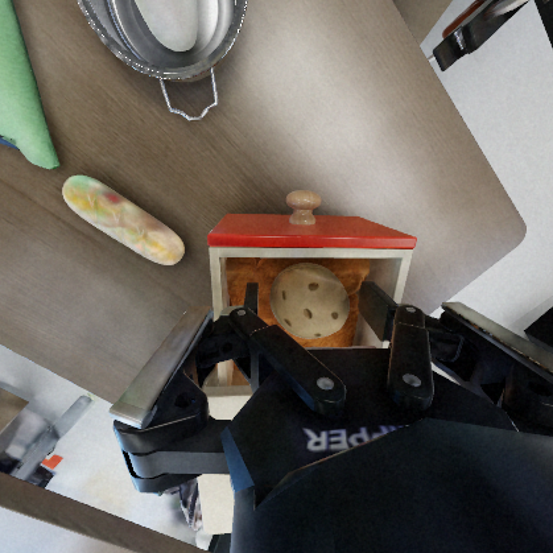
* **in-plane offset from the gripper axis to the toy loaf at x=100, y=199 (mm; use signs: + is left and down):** [153, -56]
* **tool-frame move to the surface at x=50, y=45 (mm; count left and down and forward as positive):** [174, -156, 73]
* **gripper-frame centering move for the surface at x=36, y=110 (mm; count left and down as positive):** [191, -116]
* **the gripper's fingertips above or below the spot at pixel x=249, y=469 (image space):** above
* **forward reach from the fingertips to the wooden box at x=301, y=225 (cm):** 1.0
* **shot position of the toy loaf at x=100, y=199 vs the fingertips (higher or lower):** higher
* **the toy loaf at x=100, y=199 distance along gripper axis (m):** 0.051
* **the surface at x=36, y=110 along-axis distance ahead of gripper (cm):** 6.6
